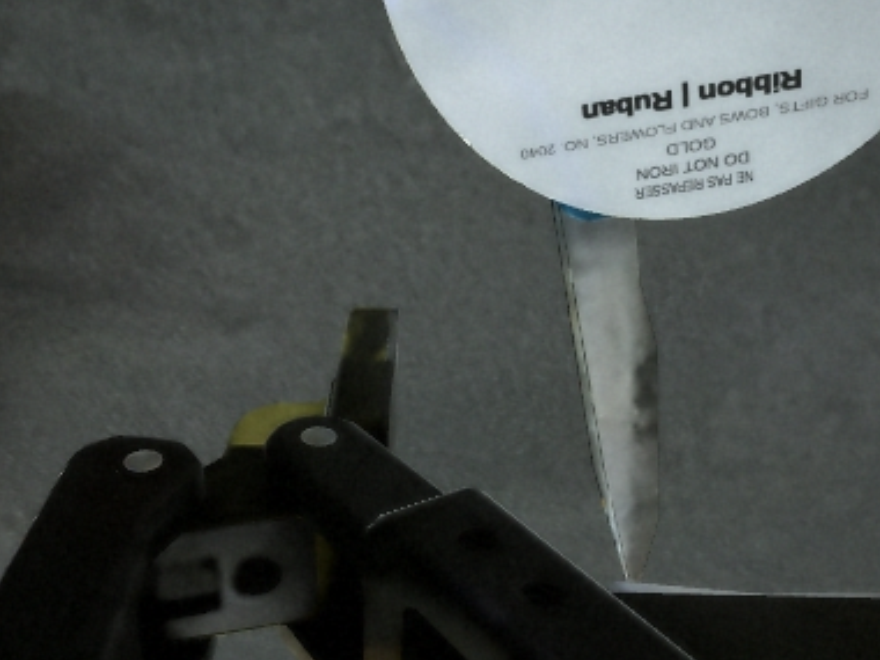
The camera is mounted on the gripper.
(1) In this image, is pixel 800,56 less than 1 inch from the tips of the fingers?
a. No
b. Yes
Solution: a
(2) In this image, is pixel 202,378 less than 20 inches from the tips of the fingers?
a. Yes
b. No
Solution: a
(3) In this image, is pixel 218,82 less than 20 inches from the tips of the fingers?
a. Yes
b. No
Solution: a
